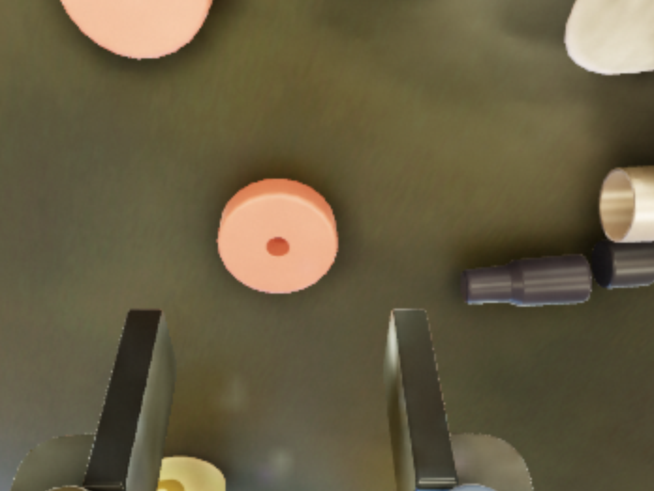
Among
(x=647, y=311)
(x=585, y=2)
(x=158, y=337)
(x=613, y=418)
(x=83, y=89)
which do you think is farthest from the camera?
(x=613, y=418)

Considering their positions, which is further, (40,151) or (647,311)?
(647,311)

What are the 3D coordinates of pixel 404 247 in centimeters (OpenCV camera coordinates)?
(2.5, 0.1, 20.3)

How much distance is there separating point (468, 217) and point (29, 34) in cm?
13.7

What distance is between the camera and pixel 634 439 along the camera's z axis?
0.866ft

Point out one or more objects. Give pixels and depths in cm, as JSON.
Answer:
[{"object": "small orange disc", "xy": [260, 226], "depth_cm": 18.2}]

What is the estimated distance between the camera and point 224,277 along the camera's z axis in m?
0.207

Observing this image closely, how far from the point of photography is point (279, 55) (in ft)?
0.547

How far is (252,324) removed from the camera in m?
0.219

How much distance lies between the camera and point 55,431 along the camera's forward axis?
0.247m

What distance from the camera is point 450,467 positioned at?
95mm

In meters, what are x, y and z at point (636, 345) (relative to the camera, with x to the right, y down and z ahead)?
(0.116, 0.038, 0.233)

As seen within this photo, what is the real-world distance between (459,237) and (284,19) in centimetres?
8.8

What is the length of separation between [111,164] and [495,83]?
0.113 metres

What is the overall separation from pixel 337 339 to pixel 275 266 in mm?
49

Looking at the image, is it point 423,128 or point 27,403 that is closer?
point 423,128

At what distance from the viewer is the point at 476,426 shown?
0.255 metres

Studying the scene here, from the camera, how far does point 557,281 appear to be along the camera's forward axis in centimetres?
19.5
